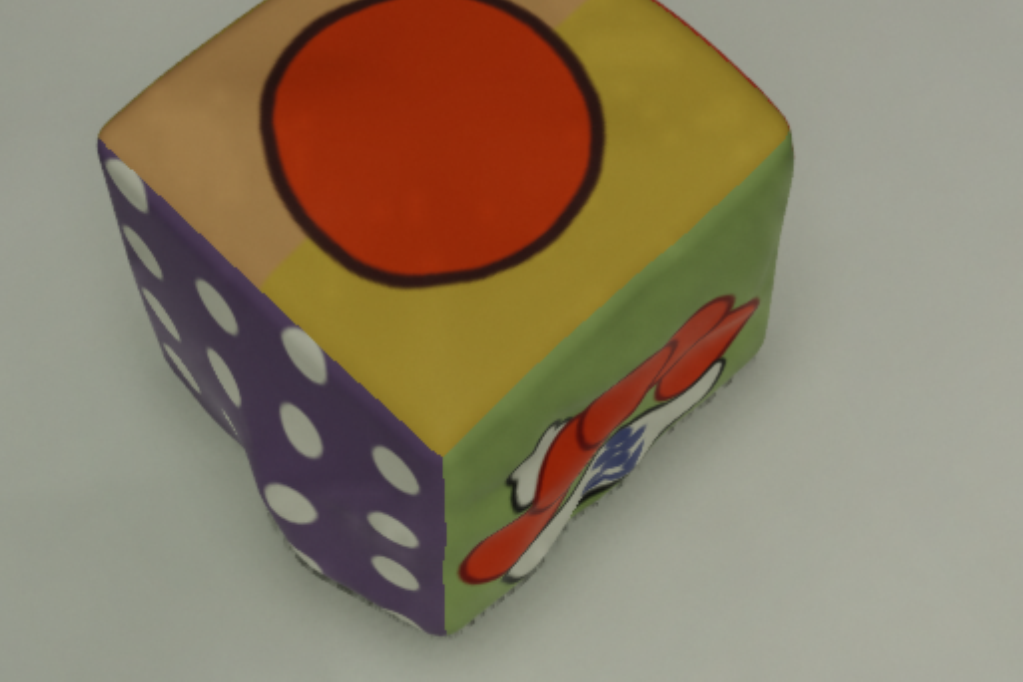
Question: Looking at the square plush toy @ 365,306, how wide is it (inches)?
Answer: 3.7 inches

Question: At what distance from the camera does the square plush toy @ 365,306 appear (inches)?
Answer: Close to 16.7 inches.

